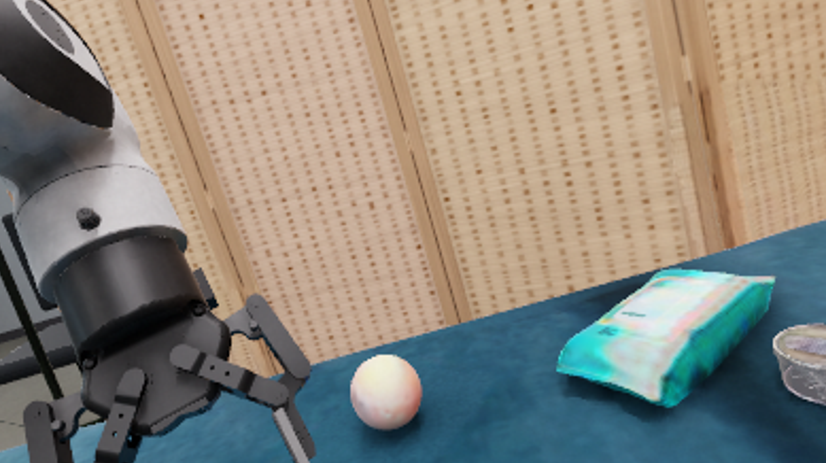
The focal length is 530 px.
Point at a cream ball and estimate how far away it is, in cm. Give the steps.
Pixel: (374, 393)
Edges: (386, 355), (386, 428)
Span in the image = 428 − 355 = 73 px
Real span ≈ 6.0 cm
Depth = focal length × real span / span in the image = 530 × 6.0 / 73 = 43.6 cm
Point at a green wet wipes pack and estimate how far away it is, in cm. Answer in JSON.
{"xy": [695, 323], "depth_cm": 43.0}
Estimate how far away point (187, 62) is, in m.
1.170
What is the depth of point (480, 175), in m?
1.159
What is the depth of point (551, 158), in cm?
109.3
